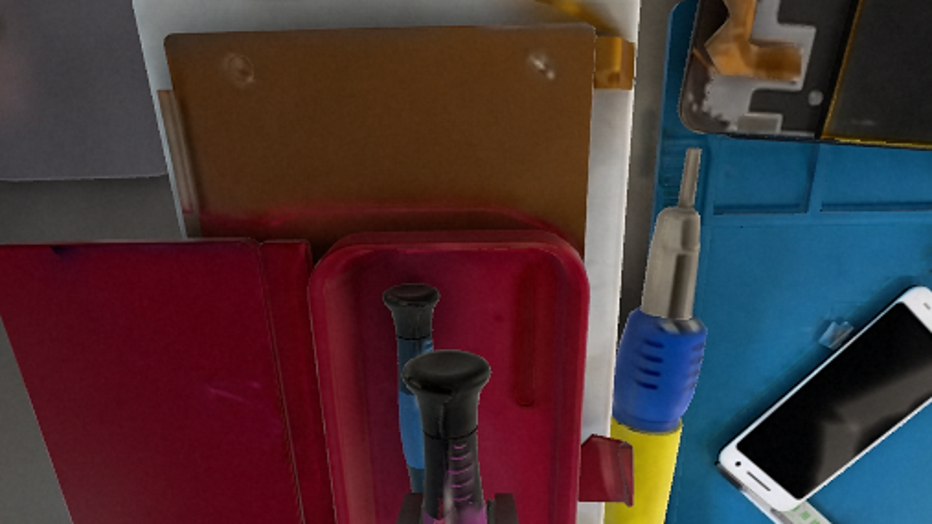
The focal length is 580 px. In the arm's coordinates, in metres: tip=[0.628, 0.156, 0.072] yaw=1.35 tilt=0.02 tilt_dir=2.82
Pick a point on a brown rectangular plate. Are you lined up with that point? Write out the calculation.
Brown rectangular plate: pixel (352, 105)
Where the gripper would land: (467, 413)
Error right in the picture: about -0.032 m
Error up in the picture: about 0.095 m
Picture right, in the arm's axes = (cos(yaw), sin(yaw)) = (cos(1.35), sin(1.35)) = (0.219, 0.976)
Picture up, in the arm's axes = (-sin(yaw), cos(yaw)) = (-0.976, 0.219)
Move = error right * picture right + error up * picture up = -0.032 * (0.219, 0.976) + 0.095 * (-0.976, 0.219) = (-0.100, -0.010) m
Target = tip + move = (0.628, 0.156) + (-0.100, -0.010) = (0.528, 0.146) m
Distance to move = sqrt((-0.100)^2 + (-0.010)^2) = 0.100 m
Lined up (within 0.02 m)? 0.100 >= 0.02, so no
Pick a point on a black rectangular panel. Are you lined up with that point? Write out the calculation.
Black rectangular panel: pixel (918, 37)
Where the gripper would land: (467, 413)
Error right in the picture: about 0.160 m
Error up in the picture: about 0.119 m
Picture right, in the arm's axes = (cos(yaw), sin(yaw)) = (cos(1.35), sin(1.35)) = (0.219, 0.976)
Picture up, in the arm's axes = (-sin(yaw), cos(yaw)) = (-0.976, 0.219)
Move = error right * picture right + error up * picture up = 0.160 * (0.219, 0.976) + 0.119 * (-0.976, 0.219) = (-0.081, 0.182) m
Target = tip + move = (0.628, 0.156) + (-0.081, 0.182) = (0.547, 0.338) m
Distance to move = sqrt((-0.081)^2 + 0.182^2) = 0.199 m
Lined up (within 0.02 m)? 0.199 >= 0.02, so no
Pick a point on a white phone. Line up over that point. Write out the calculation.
White phone: pixel (875, 399)
Where the gripper would land: (467, 413)
Error right in the picture: about 0.198 m
Error up in the picture: about -0.037 m (measured in the arm's xy plane; from this camera angle, the point appears above the landing spot)
Picture right, in the arm's axes = (cos(yaw), sin(yaw)) = (cos(1.35), sin(1.35)) = (0.219, 0.976)
Picture up, in the arm's axes = (-sin(yaw), cos(yaw)) = (-0.976, 0.219)
Move = error right * picture right + error up * picture up = 0.198 * (0.219, 0.976) + (-0.037) * (-0.976, 0.219) = (0.079, 0.185) m
Target = tip + move = (0.628, 0.156) + (0.079, 0.185) = (0.707, 0.341) m
Distance to move = sqrt(0.079^2 + 0.185^2) = 0.201 m
Lined up already (within 0.02 m)? 0.201 >= 0.02, so no
